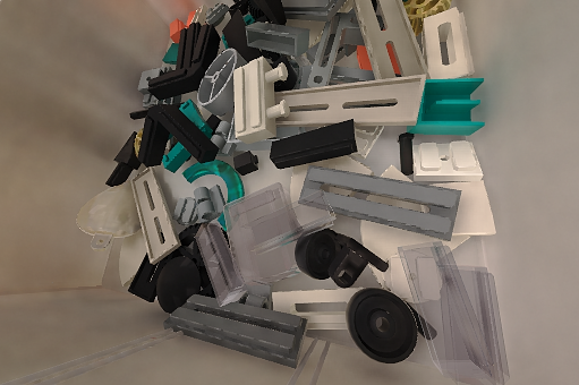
What's the actual width across the black brick at <287, 155>? [inches] Tell me briefly.
Probably around 0.5 in.
ok so the black pulley at <405, 334> and the black brick at <287, 155>, which one is further away from the camera in this shot
Tell me briefly.
The black brick lies farther out.
